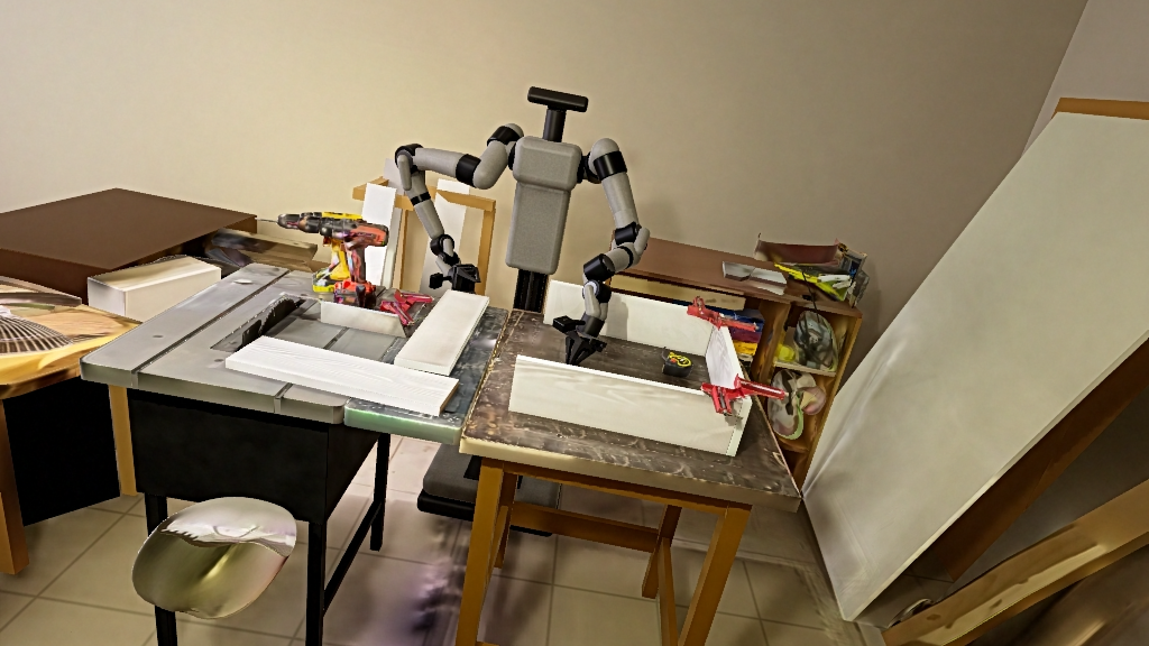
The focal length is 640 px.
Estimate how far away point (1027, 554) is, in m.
1.82
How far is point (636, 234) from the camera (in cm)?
179.1
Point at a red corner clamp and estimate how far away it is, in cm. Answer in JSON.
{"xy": [401, 305], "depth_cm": 170.5}
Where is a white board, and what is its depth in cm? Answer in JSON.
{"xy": [358, 379], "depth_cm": 131.9}
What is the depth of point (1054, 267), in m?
1.98
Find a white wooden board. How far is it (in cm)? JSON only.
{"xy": [682, 411], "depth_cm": 131.5}
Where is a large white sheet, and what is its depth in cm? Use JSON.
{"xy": [1020, 300], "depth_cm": 205.8}
